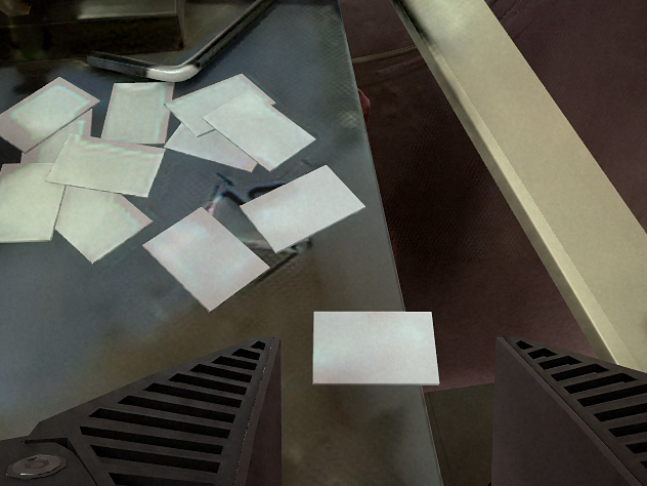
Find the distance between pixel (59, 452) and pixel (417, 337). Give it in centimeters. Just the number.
9.5
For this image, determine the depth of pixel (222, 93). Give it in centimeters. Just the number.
20.8
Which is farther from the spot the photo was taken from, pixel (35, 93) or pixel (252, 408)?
pixel (35, 93)
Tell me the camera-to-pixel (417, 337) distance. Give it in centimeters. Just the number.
15.7
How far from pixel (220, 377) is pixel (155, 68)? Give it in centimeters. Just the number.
13.7
